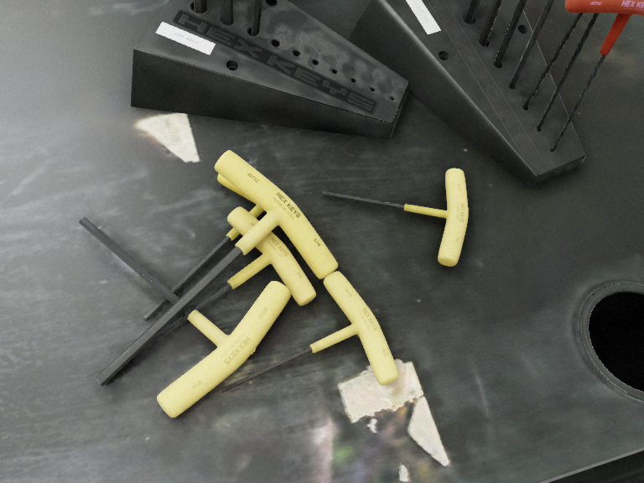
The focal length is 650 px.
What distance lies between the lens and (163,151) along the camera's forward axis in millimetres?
475

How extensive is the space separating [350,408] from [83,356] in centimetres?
16.4

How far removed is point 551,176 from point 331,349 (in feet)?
0.73

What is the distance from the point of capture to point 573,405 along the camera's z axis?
406 millimetres

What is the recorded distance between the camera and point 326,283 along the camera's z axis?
1.383 ft

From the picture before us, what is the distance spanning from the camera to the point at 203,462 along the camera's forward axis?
1.203 ft

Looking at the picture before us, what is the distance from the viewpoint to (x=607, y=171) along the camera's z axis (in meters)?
0.51

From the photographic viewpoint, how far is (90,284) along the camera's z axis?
0.41 m

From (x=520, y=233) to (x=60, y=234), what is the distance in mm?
319

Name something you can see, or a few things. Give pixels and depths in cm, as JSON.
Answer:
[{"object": "yellow hex key", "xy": [279, 256], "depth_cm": 42.0}, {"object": "black tool stand", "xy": [224, 78], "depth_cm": 47.3}, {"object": "smallest red wrench", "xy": [576, 5], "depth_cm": 37.9}]

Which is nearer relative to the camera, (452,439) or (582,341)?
(452,439)

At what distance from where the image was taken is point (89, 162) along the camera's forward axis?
463 millimetres

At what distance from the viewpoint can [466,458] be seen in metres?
0.38

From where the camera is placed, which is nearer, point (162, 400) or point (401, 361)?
point (162, 400)

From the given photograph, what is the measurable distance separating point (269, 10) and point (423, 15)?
4.82 inches

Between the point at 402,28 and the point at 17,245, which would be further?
the point at 402,28

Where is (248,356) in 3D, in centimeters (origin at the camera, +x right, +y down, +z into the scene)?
(-4.4, 7.0, 39.3)

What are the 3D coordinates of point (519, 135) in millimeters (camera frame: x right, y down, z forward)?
(150, -80, 492)
